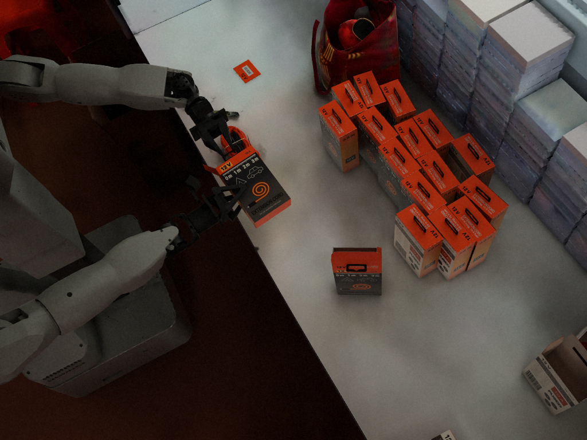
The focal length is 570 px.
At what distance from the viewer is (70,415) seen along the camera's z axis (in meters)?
2.08

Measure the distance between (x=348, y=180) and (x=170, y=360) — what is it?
1076mm

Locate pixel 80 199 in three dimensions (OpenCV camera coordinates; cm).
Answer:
(-94.1, -9.2, 250.3)

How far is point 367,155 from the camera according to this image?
1.47 m

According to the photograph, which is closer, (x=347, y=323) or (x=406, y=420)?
(x=406, y=420)

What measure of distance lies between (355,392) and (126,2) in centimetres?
148.1

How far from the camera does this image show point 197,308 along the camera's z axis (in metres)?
2.20

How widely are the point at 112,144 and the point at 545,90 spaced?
1967 mm

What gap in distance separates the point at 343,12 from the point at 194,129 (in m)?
0.56

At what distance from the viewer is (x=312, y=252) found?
1.42 m

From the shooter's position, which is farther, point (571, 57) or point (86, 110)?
point (86, 110)

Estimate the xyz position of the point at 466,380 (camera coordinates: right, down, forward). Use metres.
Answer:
(0.377, 0.351, 1.235)

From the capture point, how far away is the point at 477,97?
53.11 inches

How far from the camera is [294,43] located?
68.31 inches

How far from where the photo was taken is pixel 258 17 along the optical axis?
180.5 centimetres

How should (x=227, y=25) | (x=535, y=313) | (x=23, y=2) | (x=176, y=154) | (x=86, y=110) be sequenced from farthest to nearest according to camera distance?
(x=86, y=110), (x=23, y=2), (x=176, y=154), (x=227, y=25), (x=535, y=313)

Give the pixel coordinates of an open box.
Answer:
(561, 361)

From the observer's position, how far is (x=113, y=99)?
4.751 feet
